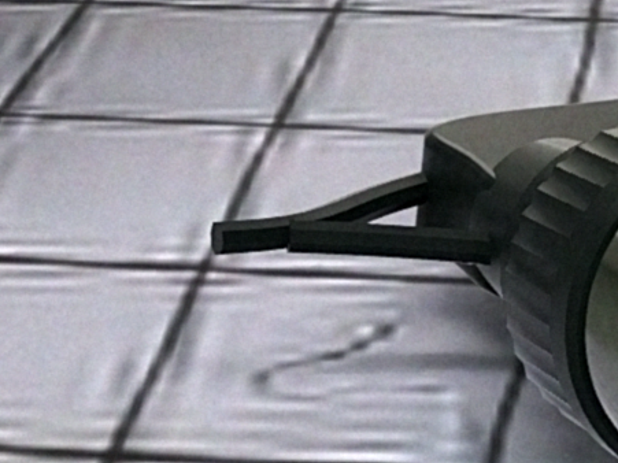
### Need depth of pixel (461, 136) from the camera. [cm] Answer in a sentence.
Relative to the camera, pixel (461, 136) sits at a depth of 33.4 centimeters.

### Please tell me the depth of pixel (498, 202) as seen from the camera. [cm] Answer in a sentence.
The z-distance from the camera to pixel (498, 202) is 31.7 centimeters.

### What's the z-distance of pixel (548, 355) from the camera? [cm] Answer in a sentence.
Relative to the camera, pixel (548, 355) sits at a depth of 28.9 centimeters.

